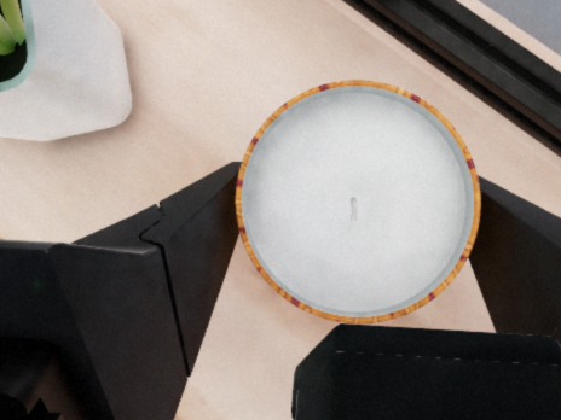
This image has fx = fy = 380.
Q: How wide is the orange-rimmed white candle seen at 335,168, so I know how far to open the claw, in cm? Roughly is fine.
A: 6
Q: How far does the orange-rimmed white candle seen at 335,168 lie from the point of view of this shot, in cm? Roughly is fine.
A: 10
